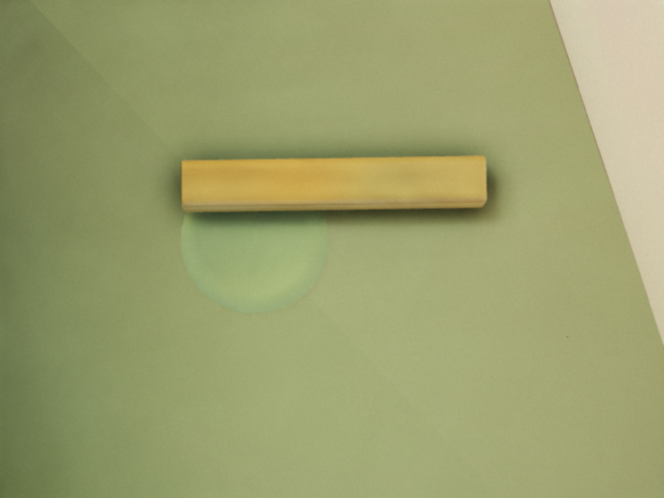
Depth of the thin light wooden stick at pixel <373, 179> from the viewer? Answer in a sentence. The estimated depth of the thin light wooden stick at pixel <373, 179> from the camera is 402 mm.
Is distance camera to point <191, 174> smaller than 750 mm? yes
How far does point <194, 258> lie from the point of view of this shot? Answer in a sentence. From the lens, point <194, 258> is about 409 mm away.
